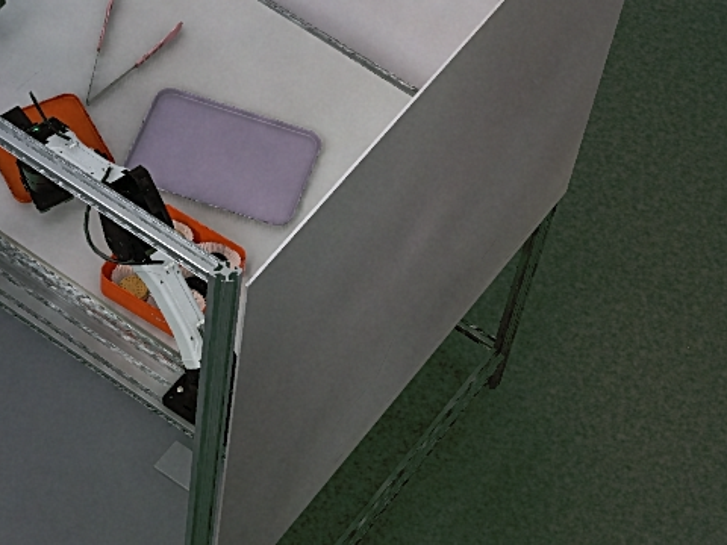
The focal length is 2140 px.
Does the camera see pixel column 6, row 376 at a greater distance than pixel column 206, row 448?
Yes
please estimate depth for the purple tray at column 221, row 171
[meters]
3.78
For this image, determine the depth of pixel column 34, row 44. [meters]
3.89
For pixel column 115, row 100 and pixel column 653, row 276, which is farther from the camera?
pixel column 653, row 276
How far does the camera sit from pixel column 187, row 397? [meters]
3.49
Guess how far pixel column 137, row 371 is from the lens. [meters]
3.53
